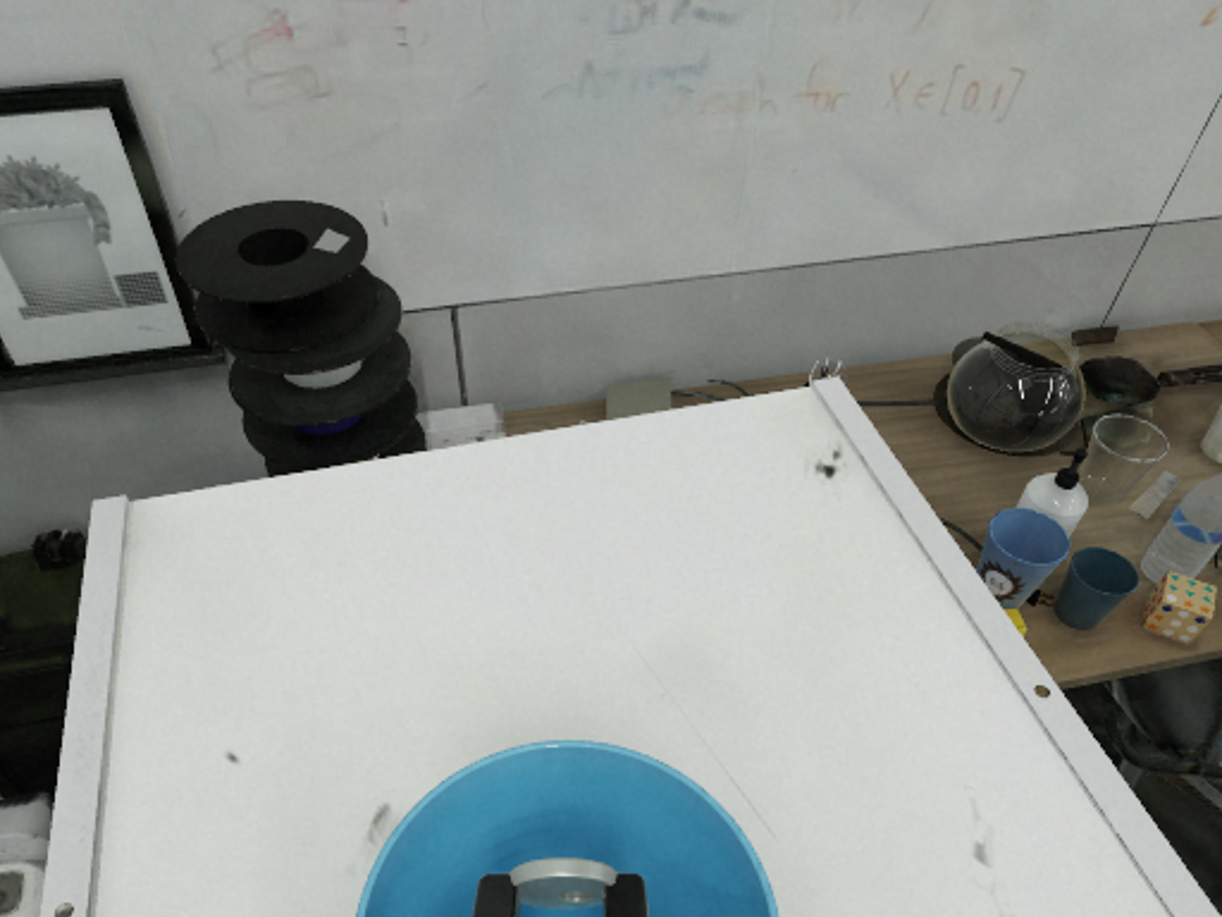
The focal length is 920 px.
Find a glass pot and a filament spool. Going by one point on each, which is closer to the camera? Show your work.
Glass pot: at (1003, 419), depth ≈ 129.9 cm
Filament spool: at (375, 366), depth ≈ 105.9 cm
Compare the depths: 105.9 < 129.9
Closer: filament spool
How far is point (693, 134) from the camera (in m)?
1.165
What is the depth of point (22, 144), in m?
1.002
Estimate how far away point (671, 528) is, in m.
0.347
